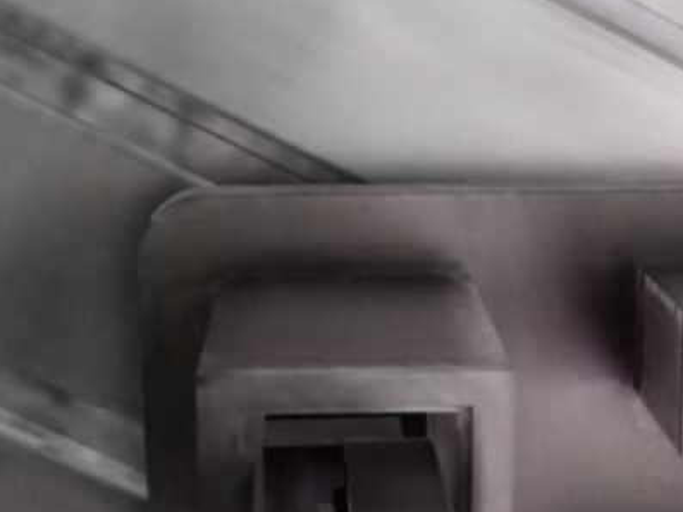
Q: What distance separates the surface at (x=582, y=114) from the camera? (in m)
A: 0.185m from the camera.
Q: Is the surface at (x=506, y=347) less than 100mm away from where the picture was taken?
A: Nope.
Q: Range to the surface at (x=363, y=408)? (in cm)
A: The depth is 14.3cm.
